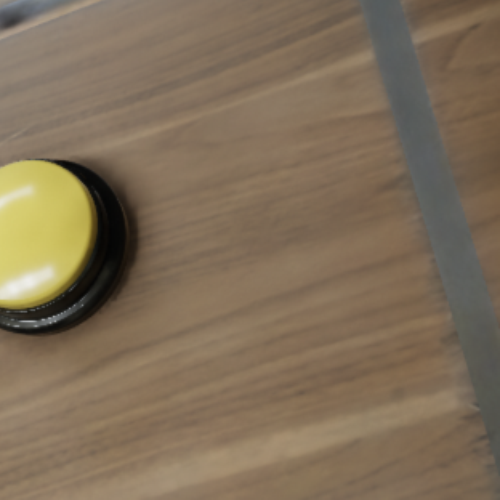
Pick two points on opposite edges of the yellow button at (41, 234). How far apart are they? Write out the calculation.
Real size ≈ 8.4 cm
Edge pixels: (41, 159), (41, 336)
Apparent size = 336 − 159 = 177 px
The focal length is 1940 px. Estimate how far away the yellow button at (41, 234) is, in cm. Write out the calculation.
Distance from the camera = focal length × real size / apparent size = 1940 × 8.4 / 177 = 92.1 cm
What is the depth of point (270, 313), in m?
0.888
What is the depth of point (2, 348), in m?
0.936
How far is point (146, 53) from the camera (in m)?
0.961
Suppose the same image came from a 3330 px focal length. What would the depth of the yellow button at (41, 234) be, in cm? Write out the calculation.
Distance from the camera = focal length × real size / apparent size = 3330 × 8.4 / 177 = 158.0 cm
